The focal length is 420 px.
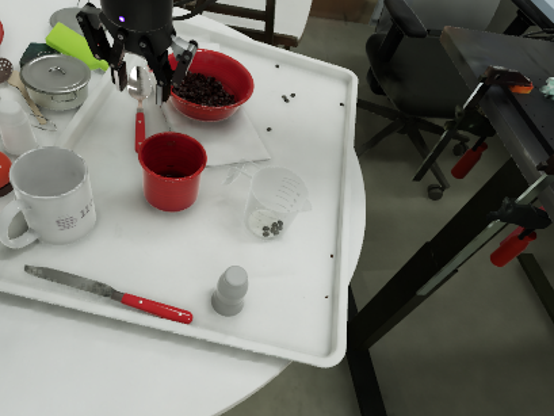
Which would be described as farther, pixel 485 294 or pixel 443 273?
pixel 485 294

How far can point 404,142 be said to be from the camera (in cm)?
206.5

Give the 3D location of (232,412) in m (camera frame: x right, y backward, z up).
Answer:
(-0.123, -1.126, -0.562)

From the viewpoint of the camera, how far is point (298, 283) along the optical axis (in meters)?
0.58

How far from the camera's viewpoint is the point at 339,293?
55.7cm

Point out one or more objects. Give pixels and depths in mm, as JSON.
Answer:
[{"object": "red mug", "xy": [178, 191], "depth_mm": 560}, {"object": "clear measuring cup", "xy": [271, 221], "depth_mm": 557}, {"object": "small white bottle", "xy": [19, 129], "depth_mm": 575}]

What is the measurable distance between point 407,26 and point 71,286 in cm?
133.5

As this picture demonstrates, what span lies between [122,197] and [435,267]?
65.0 cm

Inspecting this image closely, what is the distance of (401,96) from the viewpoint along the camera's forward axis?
4.911 feet

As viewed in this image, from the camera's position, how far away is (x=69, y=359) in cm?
45.3

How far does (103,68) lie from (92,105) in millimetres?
121

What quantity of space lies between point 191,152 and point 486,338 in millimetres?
1344

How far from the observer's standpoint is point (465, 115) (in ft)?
2.33

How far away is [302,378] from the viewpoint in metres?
1.23

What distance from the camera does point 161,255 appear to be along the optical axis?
0.55m

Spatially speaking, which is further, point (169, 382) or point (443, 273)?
point (443, 273)

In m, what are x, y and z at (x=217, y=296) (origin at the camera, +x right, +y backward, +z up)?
(-0.073, -0.506, -0.108)

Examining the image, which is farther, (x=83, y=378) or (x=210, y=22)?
(x=210, y=22)
